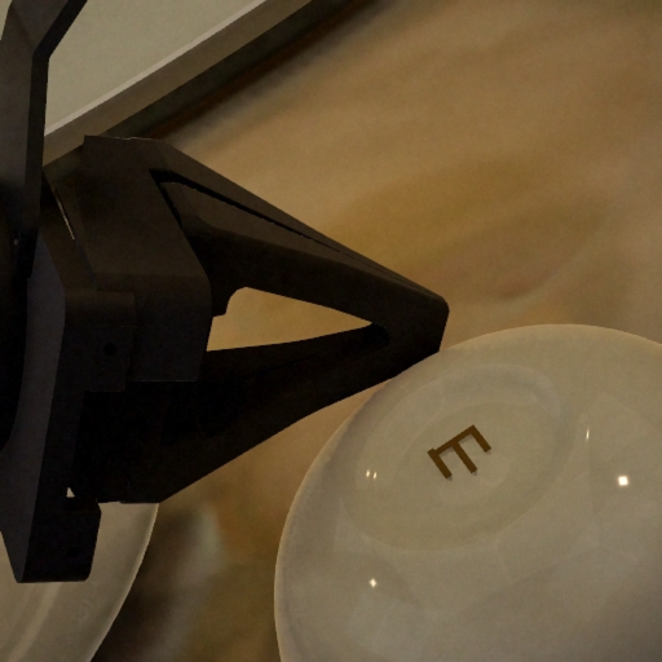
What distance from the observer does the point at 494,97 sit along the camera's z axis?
53.4 cm

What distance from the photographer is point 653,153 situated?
1.586ft

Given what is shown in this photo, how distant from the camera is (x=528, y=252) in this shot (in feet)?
1.568

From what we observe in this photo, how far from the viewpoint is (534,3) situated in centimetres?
55.9

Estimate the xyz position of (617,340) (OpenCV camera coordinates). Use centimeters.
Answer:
(6.0, 0.2, 38.7)

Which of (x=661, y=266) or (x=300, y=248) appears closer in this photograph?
(x=300, y=248)

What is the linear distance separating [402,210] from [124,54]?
12.6 centimetres

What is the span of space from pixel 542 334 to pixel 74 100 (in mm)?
241

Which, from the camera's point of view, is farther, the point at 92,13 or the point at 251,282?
the point at 92,13

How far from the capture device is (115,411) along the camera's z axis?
0.375 meters

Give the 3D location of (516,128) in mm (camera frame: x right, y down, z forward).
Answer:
(52, -57, 518)

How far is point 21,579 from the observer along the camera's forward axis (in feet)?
1.161

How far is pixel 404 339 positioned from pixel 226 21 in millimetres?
197

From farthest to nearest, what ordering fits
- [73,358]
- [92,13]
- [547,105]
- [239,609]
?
1. [92,13]
2. [547,105]
3. [239,609]
4. [73,358]

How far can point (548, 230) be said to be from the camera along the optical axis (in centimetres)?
48.1

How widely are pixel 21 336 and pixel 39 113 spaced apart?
0.142 feet

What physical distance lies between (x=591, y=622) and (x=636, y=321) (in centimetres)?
11.7

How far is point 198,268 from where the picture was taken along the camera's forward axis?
34.4 centimetres

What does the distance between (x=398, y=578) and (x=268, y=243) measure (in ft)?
0.238

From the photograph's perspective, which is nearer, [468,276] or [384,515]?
[384,515]

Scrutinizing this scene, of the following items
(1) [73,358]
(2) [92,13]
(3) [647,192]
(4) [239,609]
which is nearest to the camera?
(1) [73,358]

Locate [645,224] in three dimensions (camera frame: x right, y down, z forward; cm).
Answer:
(7.9, -2.7, 46.5)

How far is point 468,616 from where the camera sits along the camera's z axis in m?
0.348
